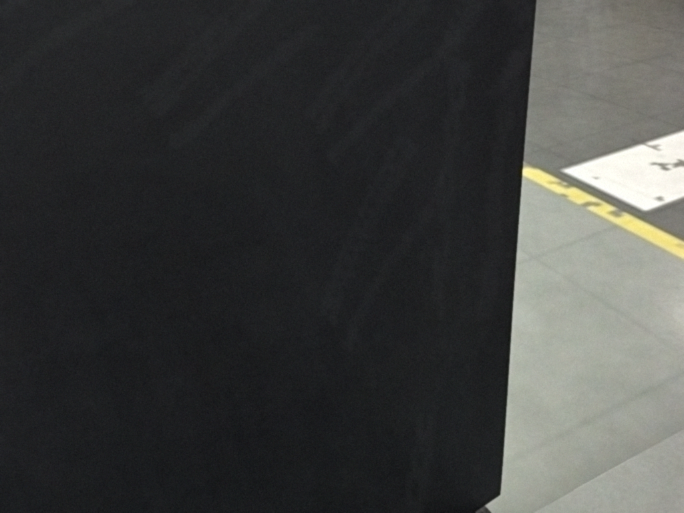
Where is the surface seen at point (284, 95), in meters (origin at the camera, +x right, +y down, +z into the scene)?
(-0.057, -0.160, 0.699)

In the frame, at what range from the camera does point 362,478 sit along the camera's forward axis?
101.3cm

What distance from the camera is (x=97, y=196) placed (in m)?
0.647

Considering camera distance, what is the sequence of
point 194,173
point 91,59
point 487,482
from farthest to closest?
point 487,482
point 194,173
point 91,59

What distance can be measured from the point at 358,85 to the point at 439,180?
0.593 feet

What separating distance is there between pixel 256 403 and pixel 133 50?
0.438 metres

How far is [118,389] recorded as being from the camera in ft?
2.451

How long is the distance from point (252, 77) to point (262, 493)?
0.543 meters

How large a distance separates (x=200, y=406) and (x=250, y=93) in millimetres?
364

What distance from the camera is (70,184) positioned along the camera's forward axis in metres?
0.630

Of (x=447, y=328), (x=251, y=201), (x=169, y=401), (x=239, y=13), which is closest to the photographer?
(x=239, y=13)

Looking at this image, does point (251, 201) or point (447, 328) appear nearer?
point (251, 201)

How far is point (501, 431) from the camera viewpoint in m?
1.172

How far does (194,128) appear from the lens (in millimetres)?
666

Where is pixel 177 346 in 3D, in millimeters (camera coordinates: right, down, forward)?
(-178, 97, 760)

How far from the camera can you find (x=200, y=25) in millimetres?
628

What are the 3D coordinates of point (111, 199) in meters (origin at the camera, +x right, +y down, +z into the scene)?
(-0.215, -0.053, 0.655)

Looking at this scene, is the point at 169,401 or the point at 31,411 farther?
the point at 169,401

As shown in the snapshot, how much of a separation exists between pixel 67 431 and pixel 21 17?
41.8 centimetres

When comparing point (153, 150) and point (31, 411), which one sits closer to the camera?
point (153, 150)

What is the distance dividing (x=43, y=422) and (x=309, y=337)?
1.003ft

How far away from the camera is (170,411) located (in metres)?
0.793

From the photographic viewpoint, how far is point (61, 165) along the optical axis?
619mm
